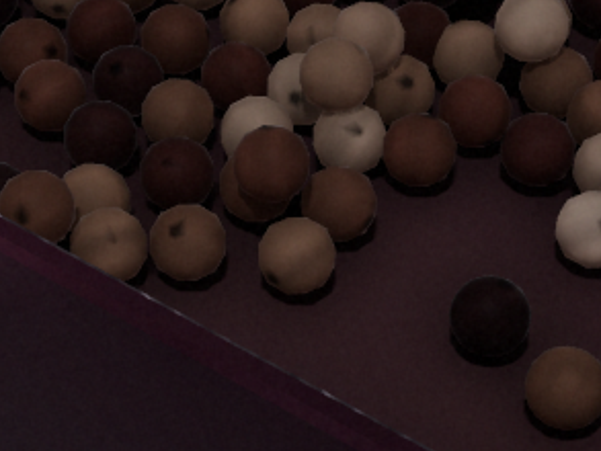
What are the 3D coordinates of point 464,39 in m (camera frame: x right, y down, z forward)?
(0.018, -0.020, 0.239)

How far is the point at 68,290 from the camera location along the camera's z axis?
6.24 inches

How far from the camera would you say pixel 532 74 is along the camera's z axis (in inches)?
9.35

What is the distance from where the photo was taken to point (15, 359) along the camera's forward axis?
172mm

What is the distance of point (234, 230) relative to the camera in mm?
231

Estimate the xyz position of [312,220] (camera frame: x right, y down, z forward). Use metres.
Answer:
(0.001, -0.001, 0.226)

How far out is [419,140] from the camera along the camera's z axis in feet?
0.752

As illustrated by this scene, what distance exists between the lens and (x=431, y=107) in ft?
0.799

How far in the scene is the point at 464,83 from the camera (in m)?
0.235

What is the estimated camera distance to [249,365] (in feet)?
0.503

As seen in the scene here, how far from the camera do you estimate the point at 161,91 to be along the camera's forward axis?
0.766 ft

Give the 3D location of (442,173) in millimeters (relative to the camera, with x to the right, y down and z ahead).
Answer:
(15, -5, 231)
